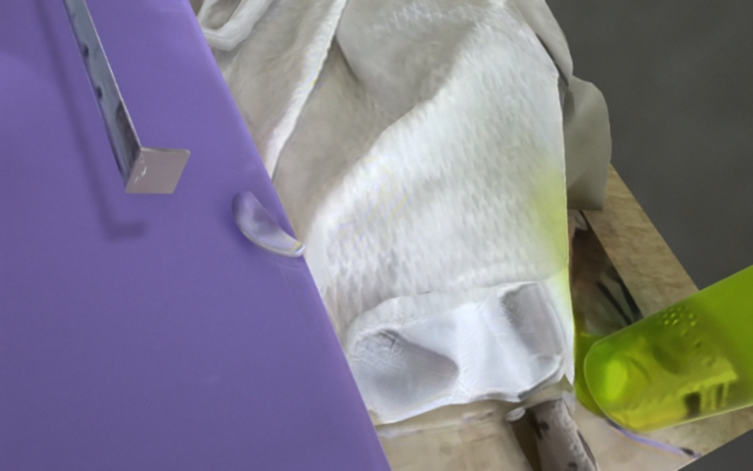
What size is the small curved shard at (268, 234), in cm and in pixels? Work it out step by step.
Actual size ≈ 3.2 cm
Edge pixels: (232, 198), (291, 257)
Size in pixels = √((291 - 232)² + (257 - 198)²) = 83 px
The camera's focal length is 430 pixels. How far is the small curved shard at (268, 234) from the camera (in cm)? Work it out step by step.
Distance = focal length · actual size / size in pixels = 430 · 3.2 / 83 = 16.6 cm
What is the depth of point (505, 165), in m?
0.32
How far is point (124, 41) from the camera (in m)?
0.19
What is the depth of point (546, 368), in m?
0.34
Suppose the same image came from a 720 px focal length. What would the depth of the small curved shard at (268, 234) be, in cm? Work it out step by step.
Distance = focal length · actual size / size in pixels = 720 · 3.2 / 83 = 27.8 cm
